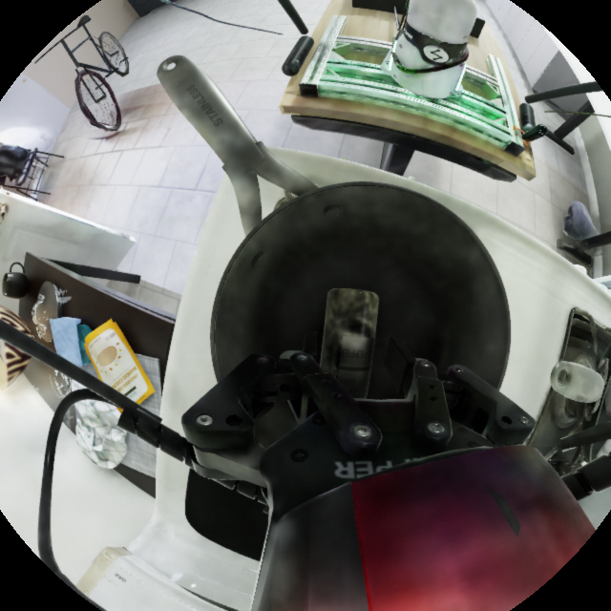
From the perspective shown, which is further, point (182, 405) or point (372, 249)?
point (182, 405)

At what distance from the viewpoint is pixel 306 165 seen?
23.7 cm

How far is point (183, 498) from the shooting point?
0.855ft

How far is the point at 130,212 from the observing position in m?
1.296

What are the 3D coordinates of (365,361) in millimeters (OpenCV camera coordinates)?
(40, 37, 162)

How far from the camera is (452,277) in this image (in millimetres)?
160

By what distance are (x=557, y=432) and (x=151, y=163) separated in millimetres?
2114

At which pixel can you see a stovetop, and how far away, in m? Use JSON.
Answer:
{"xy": [577, 310], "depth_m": 0.189}

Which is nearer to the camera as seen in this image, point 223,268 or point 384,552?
point 384,552

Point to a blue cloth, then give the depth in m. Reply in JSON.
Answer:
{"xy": [68, 326], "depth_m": 0.455}

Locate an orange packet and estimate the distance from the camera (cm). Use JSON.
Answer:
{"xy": [130, 377], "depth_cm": 43.6}

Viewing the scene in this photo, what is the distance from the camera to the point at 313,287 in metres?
0.200

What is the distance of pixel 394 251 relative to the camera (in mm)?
190

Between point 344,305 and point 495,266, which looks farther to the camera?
point 344,305

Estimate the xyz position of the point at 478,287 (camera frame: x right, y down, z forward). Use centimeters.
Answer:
(10.6, -1.1, 13.0)

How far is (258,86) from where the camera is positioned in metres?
1.207

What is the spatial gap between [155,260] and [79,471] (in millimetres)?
1153

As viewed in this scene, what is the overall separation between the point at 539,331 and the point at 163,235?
157.2cm

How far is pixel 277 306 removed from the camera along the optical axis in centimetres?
20.2

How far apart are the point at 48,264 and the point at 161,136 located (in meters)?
1.305
